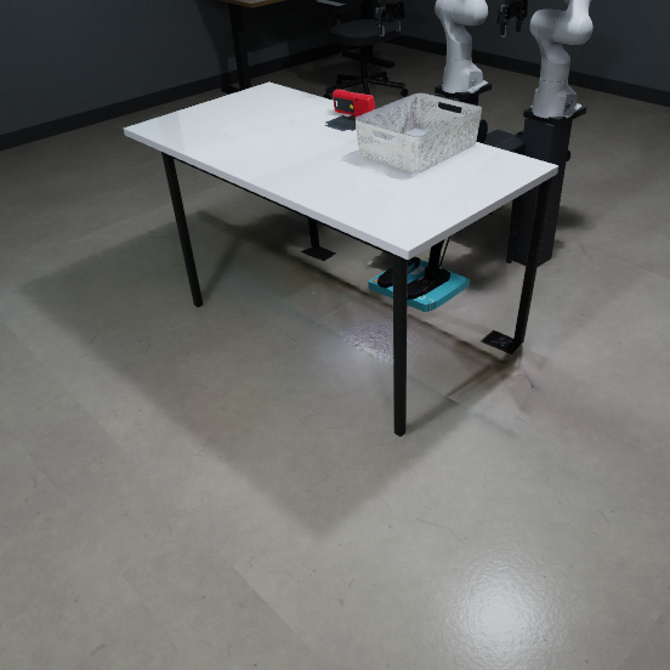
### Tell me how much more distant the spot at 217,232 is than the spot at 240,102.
roughly 0.68 metres

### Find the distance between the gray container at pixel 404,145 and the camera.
roughly 2.31 metres

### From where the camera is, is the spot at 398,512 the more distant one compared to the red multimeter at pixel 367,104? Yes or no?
no

